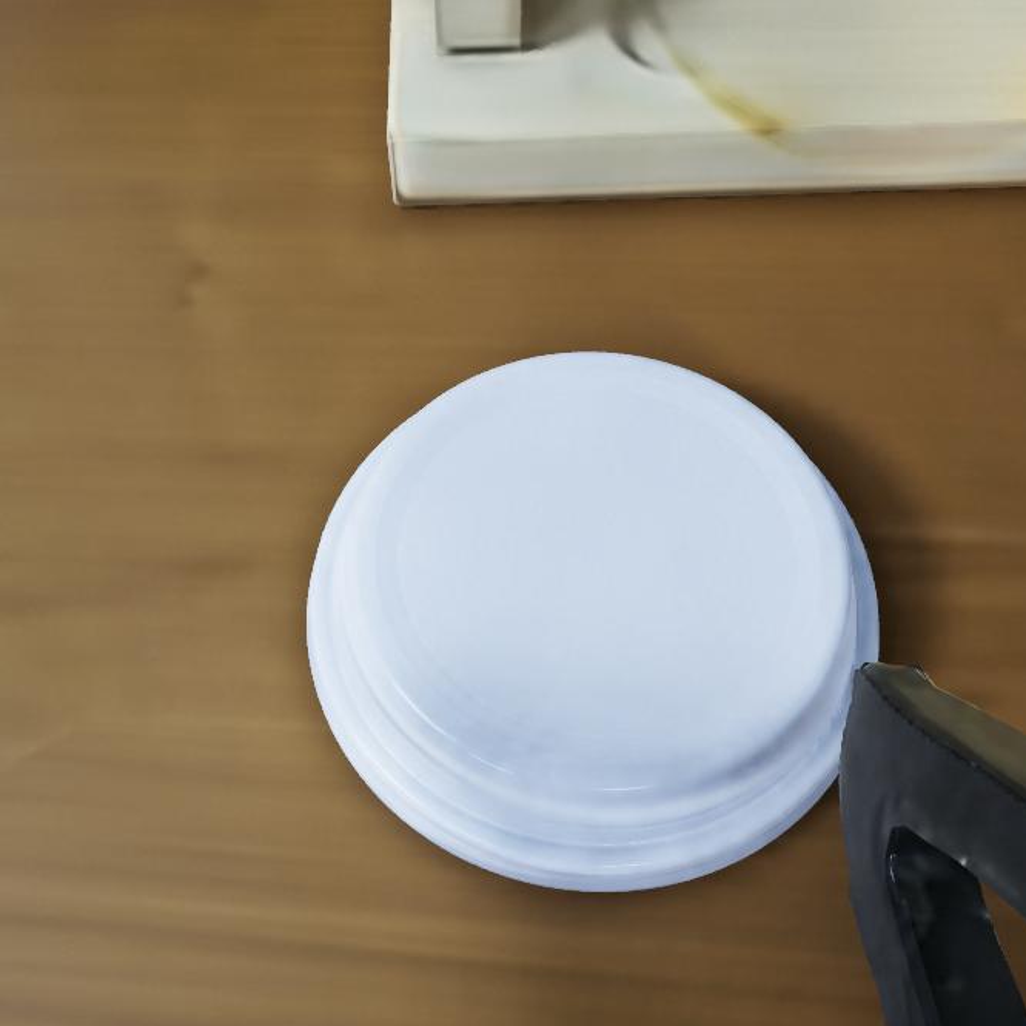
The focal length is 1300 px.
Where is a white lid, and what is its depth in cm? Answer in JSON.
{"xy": [590, 658], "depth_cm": 16.7}
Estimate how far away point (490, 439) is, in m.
0.184
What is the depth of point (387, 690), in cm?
16.7
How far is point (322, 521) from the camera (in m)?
0.201
